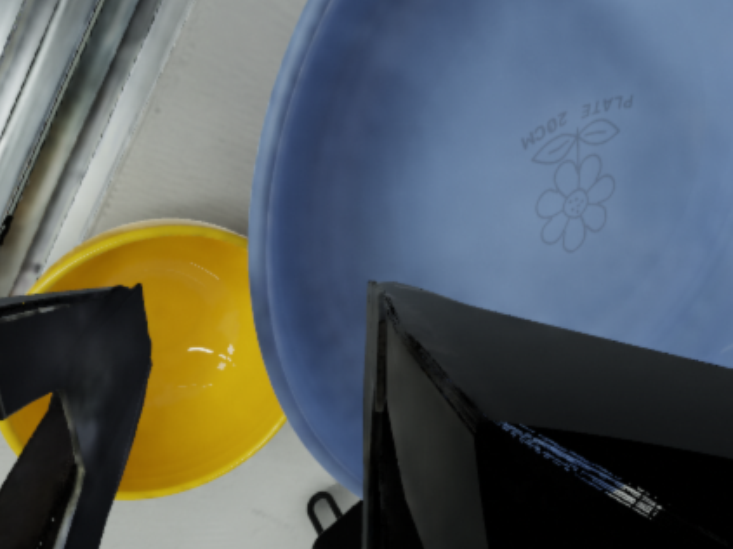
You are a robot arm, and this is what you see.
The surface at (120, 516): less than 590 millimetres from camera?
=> yes
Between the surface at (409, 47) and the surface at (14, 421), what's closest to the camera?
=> the surface at (409, 47)
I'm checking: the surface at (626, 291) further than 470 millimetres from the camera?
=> no
